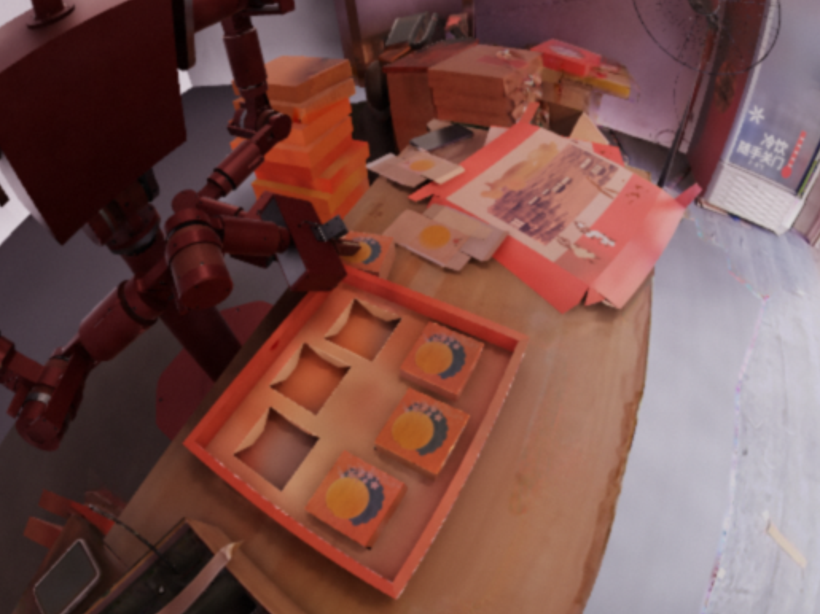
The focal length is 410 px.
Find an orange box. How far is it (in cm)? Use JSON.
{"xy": [408, 443], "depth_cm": 45.3}
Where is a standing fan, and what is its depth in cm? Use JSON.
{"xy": [695, 0], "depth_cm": 81.8}
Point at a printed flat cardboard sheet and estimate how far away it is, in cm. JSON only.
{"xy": [589, 220], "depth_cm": 67.2}
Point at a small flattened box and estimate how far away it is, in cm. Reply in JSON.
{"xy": [427, 244], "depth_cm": 71.2}
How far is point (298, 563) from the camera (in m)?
0.43
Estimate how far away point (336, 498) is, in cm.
42.5
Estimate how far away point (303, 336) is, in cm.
59.9
